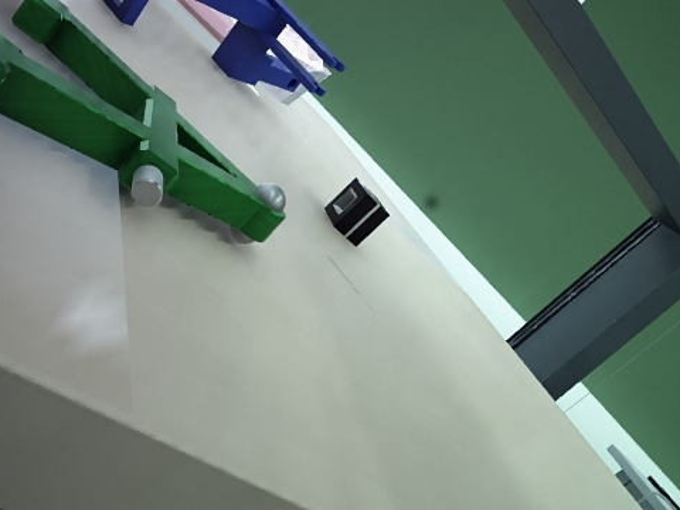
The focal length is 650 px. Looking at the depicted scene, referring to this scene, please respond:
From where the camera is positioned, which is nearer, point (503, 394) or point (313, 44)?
point (503, 394)

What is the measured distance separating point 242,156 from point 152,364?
15.9 cm

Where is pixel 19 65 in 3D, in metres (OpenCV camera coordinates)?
(-0.047, -0.028, 0.094)

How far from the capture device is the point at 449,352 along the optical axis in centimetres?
27.3

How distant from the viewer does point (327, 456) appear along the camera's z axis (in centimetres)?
10.2

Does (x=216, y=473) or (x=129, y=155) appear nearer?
(x=216, y=473)

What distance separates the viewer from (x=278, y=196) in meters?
0.14

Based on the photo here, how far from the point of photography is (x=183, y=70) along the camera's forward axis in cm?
27.0

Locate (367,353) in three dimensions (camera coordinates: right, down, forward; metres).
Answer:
(0.007, 0.025, 0.167)

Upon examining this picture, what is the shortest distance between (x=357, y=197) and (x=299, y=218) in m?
0.05

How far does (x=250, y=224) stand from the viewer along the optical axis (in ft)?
0.46

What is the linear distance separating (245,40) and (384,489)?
1.013 feet

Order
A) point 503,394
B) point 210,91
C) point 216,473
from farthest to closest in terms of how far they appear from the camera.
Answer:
point 503,394, point 210,91, point 216,473

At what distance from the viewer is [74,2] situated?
0.658 ft

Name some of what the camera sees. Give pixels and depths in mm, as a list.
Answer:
- poise [352,223]: 273 mm
- short lever [193,166]: 122 mm

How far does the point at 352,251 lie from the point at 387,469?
154 mm

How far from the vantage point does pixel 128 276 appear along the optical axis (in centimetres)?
9.3

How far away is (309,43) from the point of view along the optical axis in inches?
13.73
